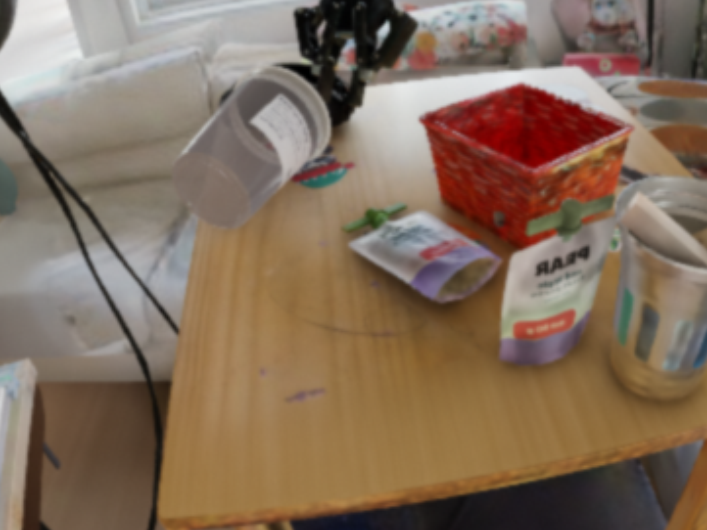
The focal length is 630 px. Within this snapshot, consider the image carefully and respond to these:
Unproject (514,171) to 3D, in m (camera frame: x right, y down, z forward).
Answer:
(0.123, -0.073, 0.473)

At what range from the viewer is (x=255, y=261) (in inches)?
21.65

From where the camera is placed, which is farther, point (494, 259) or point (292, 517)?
point (494, 259)

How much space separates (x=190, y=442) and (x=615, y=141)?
1.330ft

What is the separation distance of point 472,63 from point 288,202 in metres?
1.288

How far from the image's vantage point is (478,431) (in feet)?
1.250

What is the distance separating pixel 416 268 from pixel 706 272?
0.760 feet

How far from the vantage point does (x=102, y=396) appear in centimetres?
171.3

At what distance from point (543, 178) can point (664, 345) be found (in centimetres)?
17.0

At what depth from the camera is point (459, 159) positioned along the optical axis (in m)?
0.524

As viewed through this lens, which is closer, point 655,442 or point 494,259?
point 655,442

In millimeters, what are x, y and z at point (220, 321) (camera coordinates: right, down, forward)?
(-105, 44, 492)

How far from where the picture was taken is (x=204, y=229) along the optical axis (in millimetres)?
601

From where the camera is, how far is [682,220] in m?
0.373

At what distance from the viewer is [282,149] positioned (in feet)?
1.897

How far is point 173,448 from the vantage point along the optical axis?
0.397m
